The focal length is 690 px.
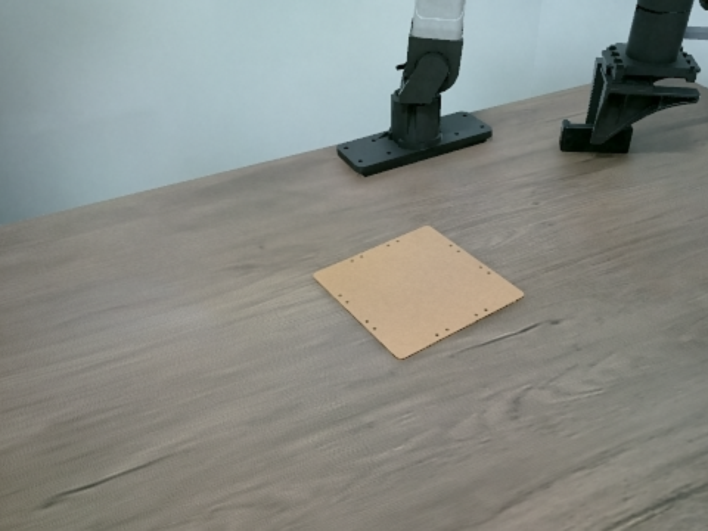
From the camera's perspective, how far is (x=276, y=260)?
0.714m

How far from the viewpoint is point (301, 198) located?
811mm

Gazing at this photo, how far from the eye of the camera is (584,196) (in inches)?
31.04

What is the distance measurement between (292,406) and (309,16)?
76.8cm

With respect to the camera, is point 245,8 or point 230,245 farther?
point 245,8

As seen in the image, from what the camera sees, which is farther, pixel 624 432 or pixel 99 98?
pixel 99 98

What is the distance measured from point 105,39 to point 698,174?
32.67 inches

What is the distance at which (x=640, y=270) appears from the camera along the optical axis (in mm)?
677

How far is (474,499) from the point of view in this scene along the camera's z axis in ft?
1.576

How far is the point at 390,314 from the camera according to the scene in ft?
2.080

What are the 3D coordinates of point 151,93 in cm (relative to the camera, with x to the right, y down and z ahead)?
(-32.0, -27.1, 108.2)

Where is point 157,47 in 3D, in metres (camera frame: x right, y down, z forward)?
(-0.301, -0.333, 1.047)

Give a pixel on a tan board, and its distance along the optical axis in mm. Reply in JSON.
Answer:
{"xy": [452, 288], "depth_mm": 661}

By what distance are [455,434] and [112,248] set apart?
0.429 metres

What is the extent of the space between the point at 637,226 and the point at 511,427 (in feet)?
1.058

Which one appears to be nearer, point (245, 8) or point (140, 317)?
point (140, 317)

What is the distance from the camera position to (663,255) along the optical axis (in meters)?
0.694

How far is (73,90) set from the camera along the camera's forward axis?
103.1cm
